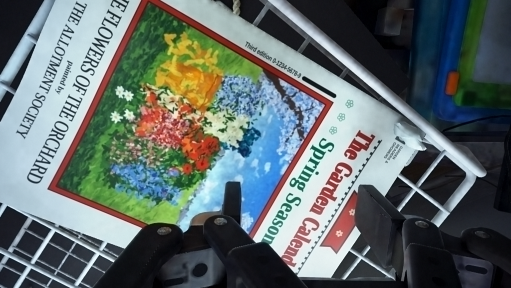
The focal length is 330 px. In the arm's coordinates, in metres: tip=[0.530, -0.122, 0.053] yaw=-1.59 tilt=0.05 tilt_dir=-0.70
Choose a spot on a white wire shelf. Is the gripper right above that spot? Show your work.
White wire shelf: pixel (408, 133)
Where the gripper would land: (291, 188)
Offset right in the image ≈ 0.058 m
Offset up in the image ≈ 0.034 m
Image right, in the arm's axes = (cos(yaw), sin(yaw)) = (cos(-1.59), sin(-1.59)) = (-0.019, -1.000)
Image up, in the arm's axes = (-sin(yaw), cos(yaw)) = (1.000, -0.019)
Move = offset right × image right + offset up × image up = 0.058 × (-0.019, -1.000) + 0.034 × (1.000, -0.019) = (0.033, -0.059) m
Target = tip + move = (0.530, -0.122) + (0.033, -0.059) = (0.563, -0.181) m
Length of the move = √(0.033² + (-0.059)²) = 0.068 m
Lined up (within 0.02 m)? 0.068 ≥ 0.02, so no
